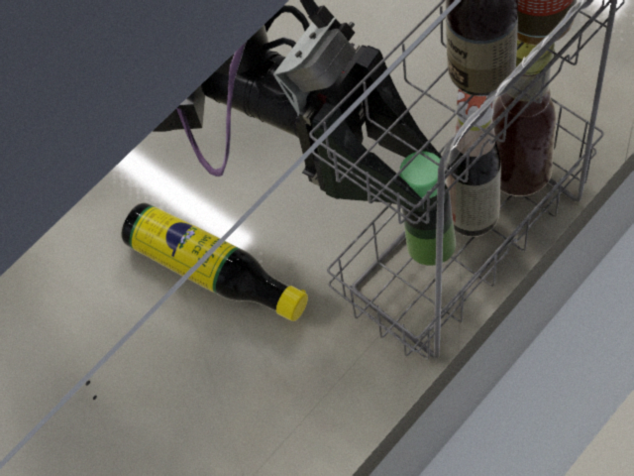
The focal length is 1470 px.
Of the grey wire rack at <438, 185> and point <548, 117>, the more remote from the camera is point <548, 117>.
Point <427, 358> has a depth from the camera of 1.27 metres.
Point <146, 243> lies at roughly 1.33 metres from the camera.
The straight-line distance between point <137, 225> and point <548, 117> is 0.38 metres.
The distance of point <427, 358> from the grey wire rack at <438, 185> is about 0.28 metres.
